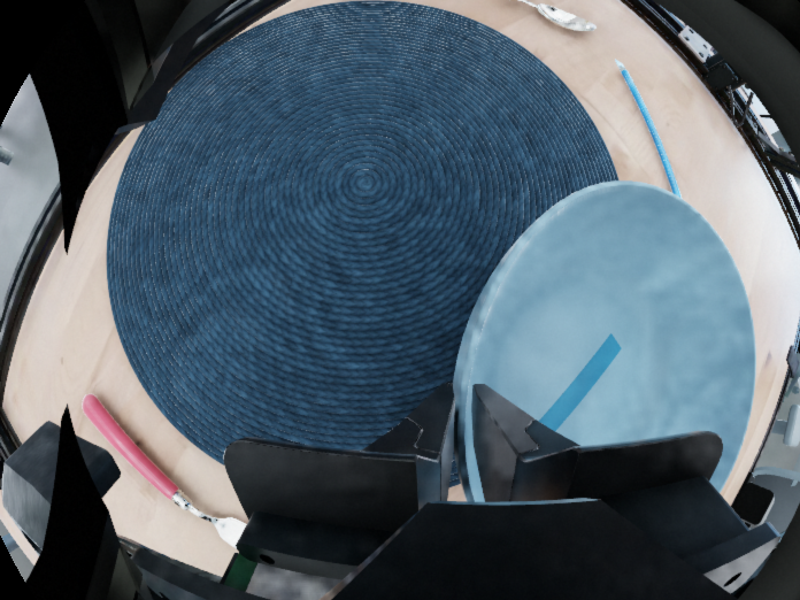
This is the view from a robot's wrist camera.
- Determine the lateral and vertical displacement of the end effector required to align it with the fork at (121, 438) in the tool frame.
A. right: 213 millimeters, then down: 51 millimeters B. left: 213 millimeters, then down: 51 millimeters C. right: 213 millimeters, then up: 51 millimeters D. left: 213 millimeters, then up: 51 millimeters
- B
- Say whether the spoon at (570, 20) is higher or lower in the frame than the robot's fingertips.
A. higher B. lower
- A
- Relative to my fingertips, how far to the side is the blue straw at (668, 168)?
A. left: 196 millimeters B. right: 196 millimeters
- B
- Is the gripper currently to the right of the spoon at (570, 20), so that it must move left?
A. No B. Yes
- A
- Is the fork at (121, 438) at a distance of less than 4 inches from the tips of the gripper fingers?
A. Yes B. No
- B
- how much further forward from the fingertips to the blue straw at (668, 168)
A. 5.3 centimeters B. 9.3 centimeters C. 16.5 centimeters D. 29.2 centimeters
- C
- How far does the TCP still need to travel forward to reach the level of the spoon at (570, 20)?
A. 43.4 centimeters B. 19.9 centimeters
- B
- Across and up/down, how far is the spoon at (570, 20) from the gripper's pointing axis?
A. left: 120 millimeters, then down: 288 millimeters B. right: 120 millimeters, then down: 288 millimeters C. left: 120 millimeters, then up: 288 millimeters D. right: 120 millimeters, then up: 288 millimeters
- D
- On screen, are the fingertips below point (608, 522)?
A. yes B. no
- B
